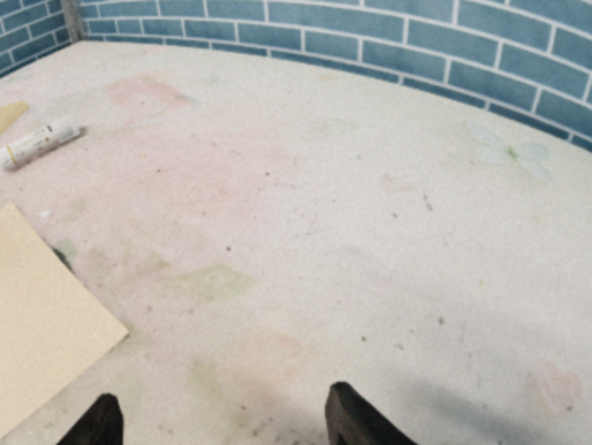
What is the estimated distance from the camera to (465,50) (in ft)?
1.325

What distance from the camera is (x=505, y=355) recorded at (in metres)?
0.184

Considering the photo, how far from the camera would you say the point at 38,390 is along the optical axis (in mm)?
151

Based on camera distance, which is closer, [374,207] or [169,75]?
[374,207]

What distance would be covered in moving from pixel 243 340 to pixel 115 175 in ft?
0.649

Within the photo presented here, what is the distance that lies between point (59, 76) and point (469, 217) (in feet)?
2.114

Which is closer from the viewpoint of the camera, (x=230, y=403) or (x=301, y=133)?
(x=230, y=403)

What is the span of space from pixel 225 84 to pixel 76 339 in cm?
35.9

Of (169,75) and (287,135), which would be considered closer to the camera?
(287,135)

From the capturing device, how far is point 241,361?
182mm

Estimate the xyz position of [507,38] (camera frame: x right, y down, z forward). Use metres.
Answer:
(0.266, -0.212, 0.364)

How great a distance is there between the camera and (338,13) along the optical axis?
0.455 metres

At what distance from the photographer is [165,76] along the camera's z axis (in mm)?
471

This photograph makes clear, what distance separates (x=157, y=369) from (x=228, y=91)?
13.61 inches

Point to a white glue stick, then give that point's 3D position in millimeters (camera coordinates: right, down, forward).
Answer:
[28,151], at (-272, -73, 305)

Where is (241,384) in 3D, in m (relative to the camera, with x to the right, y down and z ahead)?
(-0.024, 0.081, 0.172)

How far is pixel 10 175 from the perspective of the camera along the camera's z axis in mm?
297

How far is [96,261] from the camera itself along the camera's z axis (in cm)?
22.4
